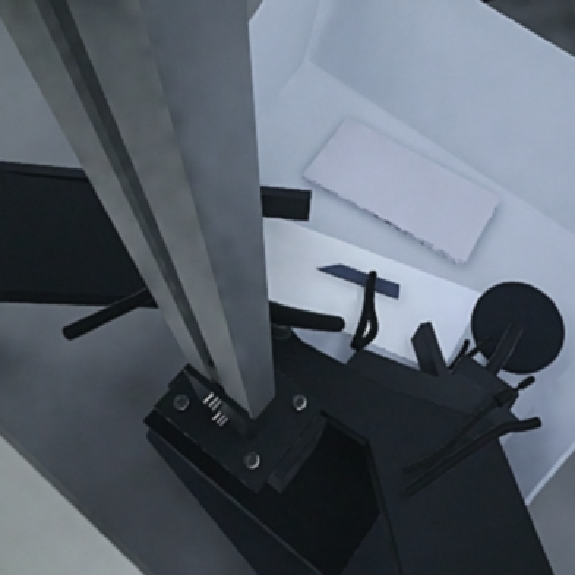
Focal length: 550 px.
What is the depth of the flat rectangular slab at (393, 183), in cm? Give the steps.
Physical size ≈ 14.7 cm
Endpoints: (326, 146), (481, 232)
Apparent size = √((481 − 326)² + (232 − 146)²) = 177 px
Depth = focal length × physical size / apparent size = 550 × 14.7 / 177 = 45.7 cm
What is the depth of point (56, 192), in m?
0.361
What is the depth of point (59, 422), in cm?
102.7
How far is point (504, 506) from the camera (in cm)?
31.2
